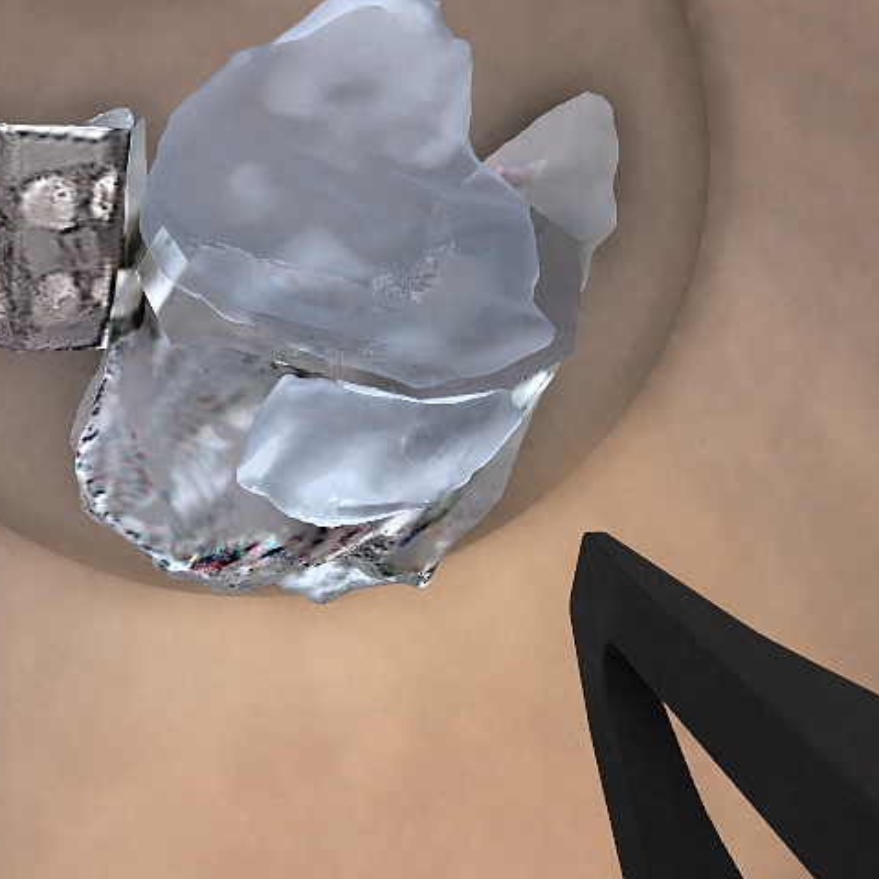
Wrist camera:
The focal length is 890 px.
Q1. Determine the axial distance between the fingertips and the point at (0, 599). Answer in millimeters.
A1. 70 mm forward.

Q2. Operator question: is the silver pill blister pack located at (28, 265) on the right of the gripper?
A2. no

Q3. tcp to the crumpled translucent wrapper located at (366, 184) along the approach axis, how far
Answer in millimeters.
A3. About 66 mm along the axis.

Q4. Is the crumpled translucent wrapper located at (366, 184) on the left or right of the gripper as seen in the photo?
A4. It's right for the crumpled translucent wrapper located at (366, 184).

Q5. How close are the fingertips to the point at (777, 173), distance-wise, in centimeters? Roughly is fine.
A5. Looks like 13 cm.

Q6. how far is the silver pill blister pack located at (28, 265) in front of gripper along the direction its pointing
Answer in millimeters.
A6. About 60 mm.

